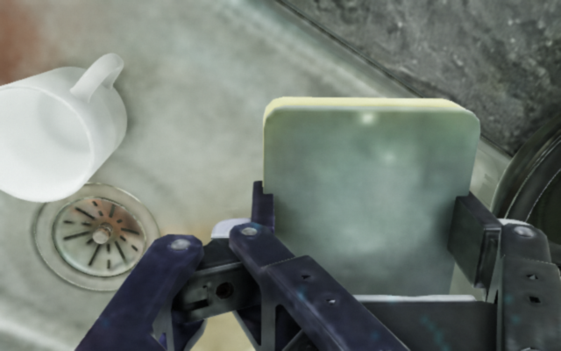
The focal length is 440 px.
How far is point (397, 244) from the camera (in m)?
0.16
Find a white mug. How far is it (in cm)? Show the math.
Pixel: (47, 141)
Edge pixels: (63, 67), (63, 198)
Size in the image = 198 − 67 = 131 px
True size ≈ 9.6 cm
Depth = focal length × true size / size in the image = 440 × 9.6 / 131 = 32.2 cm
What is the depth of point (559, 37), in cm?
21.2
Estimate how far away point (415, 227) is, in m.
0.16
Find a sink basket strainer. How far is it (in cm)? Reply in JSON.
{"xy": [95, 237], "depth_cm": 41.6}
